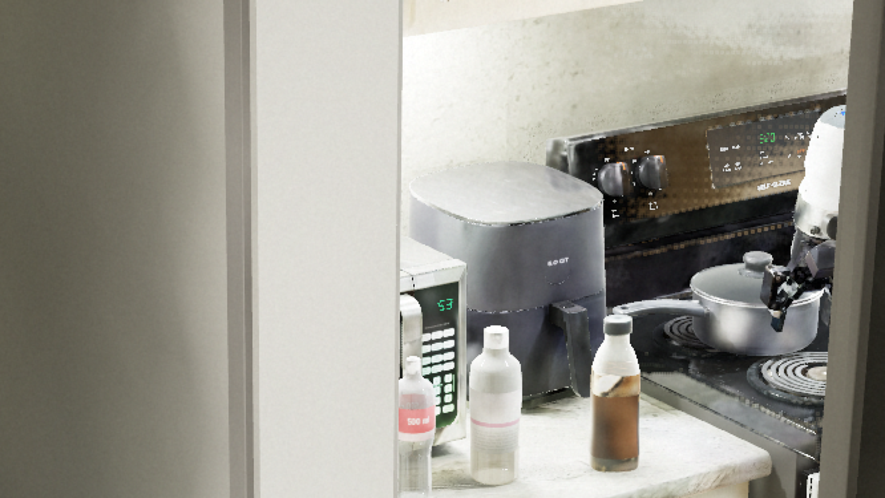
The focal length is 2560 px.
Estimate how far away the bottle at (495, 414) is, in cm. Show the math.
Actual size ≈ 21.9 cm
Opposite edges: (495, 326), (495, 484)
Size in the image = 484 - 326 = 158 px
Distance from the camera = focal length × actual size / size in the image = 2560 × 21.9 / 158 = 354.8 cm
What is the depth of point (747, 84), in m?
4.14
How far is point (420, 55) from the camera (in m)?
3.82
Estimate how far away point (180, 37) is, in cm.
263.1
